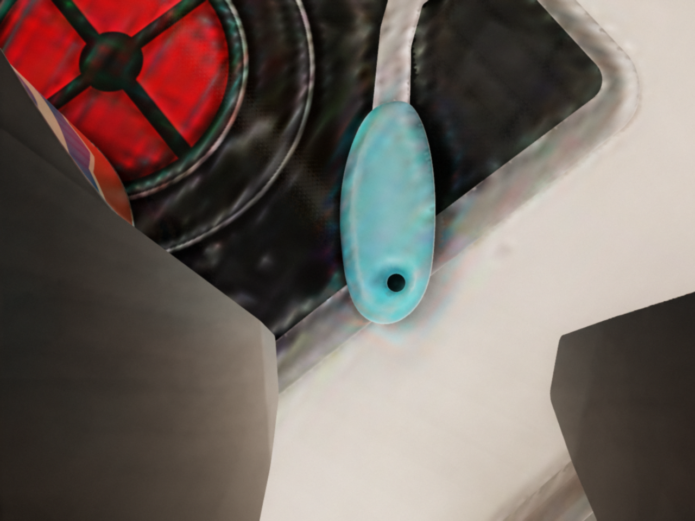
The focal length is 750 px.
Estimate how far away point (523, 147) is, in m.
0.166
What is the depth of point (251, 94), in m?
0.169
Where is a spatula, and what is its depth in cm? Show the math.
Pixel: (389, 139)
Opposite edges: (387, 2), (387, 323)
Size in the image = 323 - 2 = 321 px
Physical size ~ 7.0 cm
Depth = focal length * physical size / size in the image = 750 * 7.0 / 321 = 16.4 cm
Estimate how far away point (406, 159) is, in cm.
15.4
